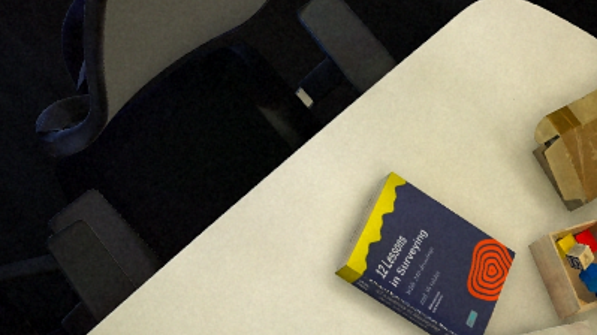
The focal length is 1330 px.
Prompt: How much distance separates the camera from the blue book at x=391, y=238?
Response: Approx. 2.02m

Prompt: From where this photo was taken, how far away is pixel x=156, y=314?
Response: Approx. 1.87m

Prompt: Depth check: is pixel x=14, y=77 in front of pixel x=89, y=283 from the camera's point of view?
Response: No

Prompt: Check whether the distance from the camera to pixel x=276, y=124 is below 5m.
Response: Yes

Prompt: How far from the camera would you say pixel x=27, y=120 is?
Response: Approx. 2.73m

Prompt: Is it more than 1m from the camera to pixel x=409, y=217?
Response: Yes

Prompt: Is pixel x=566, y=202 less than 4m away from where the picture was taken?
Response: Yes

